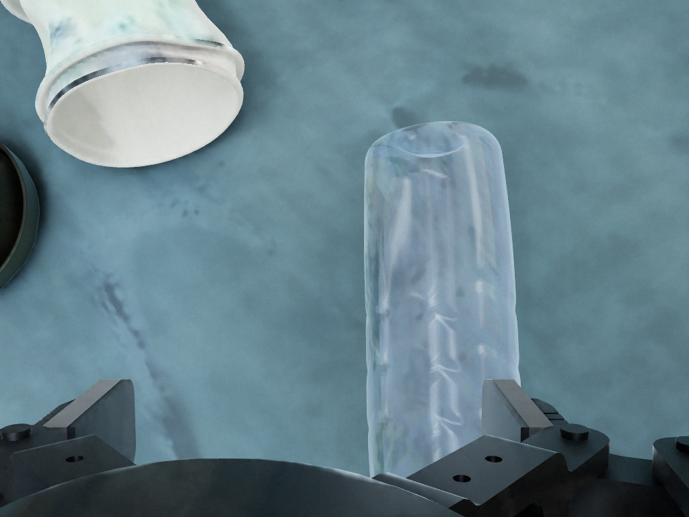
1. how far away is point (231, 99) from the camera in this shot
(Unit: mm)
292mm
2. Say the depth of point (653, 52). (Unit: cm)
31.1cm
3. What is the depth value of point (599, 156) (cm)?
30.4cm
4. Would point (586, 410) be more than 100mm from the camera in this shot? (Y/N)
Y
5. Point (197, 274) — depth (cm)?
30.4cm
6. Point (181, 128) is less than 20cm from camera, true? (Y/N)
N
